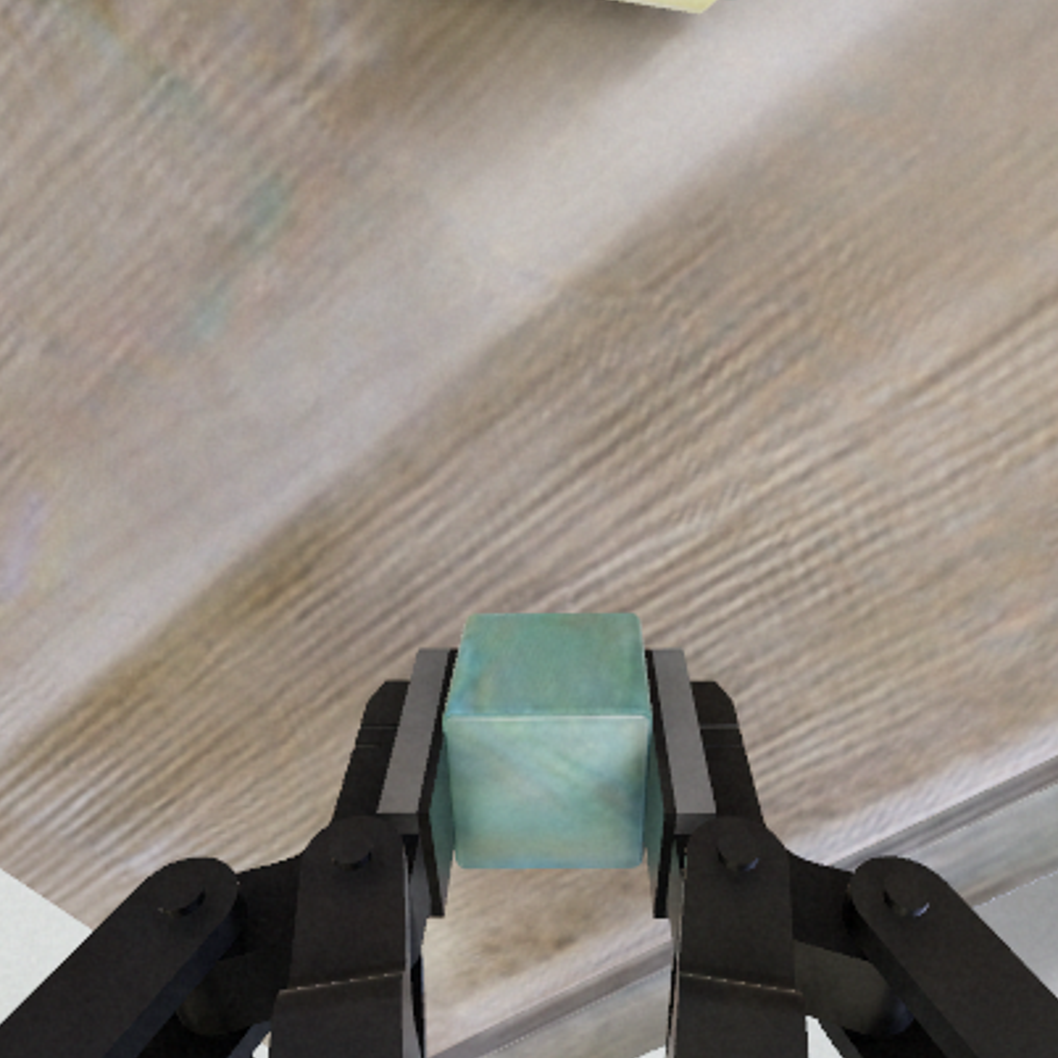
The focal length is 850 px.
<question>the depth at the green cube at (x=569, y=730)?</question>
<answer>11.8 cm.</answer>
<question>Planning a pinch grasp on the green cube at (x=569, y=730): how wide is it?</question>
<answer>2.9 cm.</answer>
